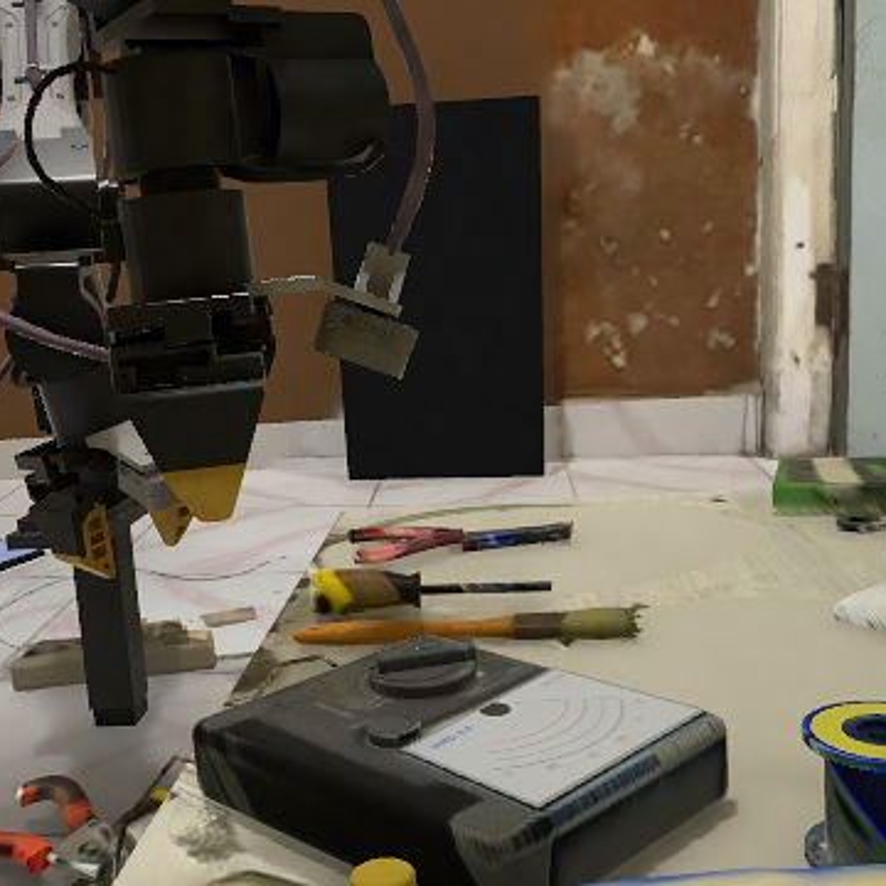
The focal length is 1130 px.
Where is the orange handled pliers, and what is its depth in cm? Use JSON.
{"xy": [77, 852], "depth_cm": 70.4}
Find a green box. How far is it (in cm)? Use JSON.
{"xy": [791, 495], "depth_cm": 83.0}
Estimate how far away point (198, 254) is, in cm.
48.5
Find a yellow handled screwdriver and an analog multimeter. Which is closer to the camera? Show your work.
Yellow handled screwdriver: pixel (326, 586), depth ~ 66.0 cm
Analog multimeter: pixel (483, 764), depth ~ 37.8 cm
Comparison: 37.8 < 66.0
Closer to the camera: analog multimeter
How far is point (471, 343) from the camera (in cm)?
181.7
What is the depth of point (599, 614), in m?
0.601
